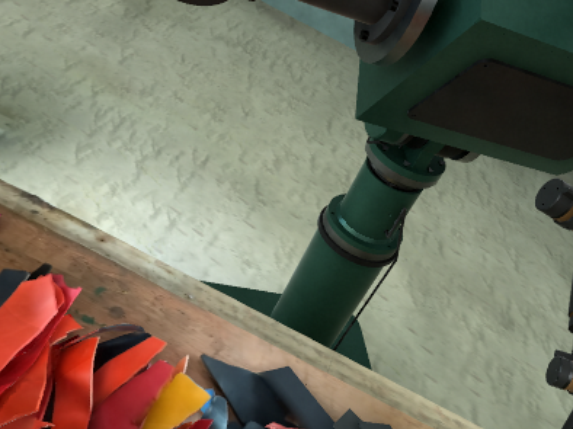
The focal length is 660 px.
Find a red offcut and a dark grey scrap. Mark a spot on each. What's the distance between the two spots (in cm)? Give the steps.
Red offcut: at (77, 412), depth ≈ 54.9 cm
Dark grey scrap: at (290, 402), depth ≈ 68.0 cm
Difference across the image ≈ 17.7 cm
Depth difference = 68.0 - 54.9 = 13.1 cm
Total distance = sqrt(difference across the image^2 + depth difference^2) = sqrt(17.7^2 + 13.1^2) = 22.0 cm
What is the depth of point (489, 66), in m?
0.645
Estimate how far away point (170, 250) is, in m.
1.867
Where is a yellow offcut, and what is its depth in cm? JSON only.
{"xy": [183, 402], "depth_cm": 59.9}
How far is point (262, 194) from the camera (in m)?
2.226
